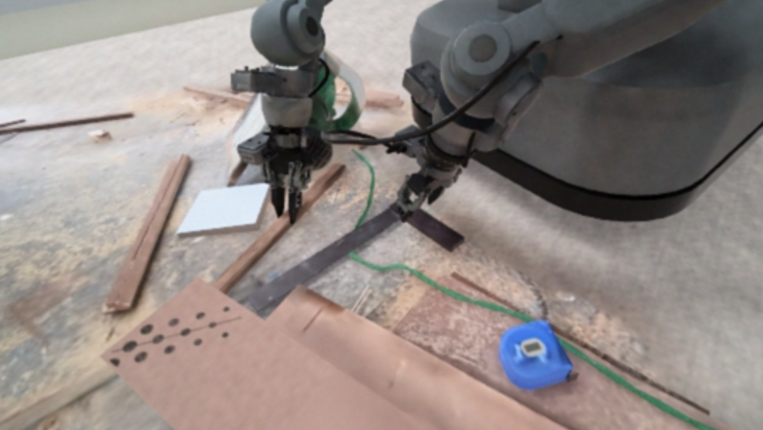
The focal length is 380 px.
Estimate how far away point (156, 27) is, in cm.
170.2
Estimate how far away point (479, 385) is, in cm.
38.3
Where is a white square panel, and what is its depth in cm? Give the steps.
Location: (237, 215)
Edges: (187, 215), (267, 206)
Size in the image = √((267 − 187)² + (215 − 206)²) = 81 px
True size ≈ 13.9 cm
Depth = focal length × true size / size in the image = 380 × 13.9 / 81 = 65.2 cm
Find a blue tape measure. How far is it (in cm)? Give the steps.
Location: (527, 355)
Edges: (501, 365), (562, 348)
Size in the image = √((562 − 501)² + (365 − 348)²) = 63 px
True size ≈ 6.8 cm
Depth = focal length × true size / size in the image = 380 × 6.8 / 63 = 41.0 cm
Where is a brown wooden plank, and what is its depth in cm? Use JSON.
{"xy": [211, 381], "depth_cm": 36.8}
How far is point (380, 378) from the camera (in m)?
0.393
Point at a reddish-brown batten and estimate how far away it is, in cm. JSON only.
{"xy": [111, 302], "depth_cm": 55.1}
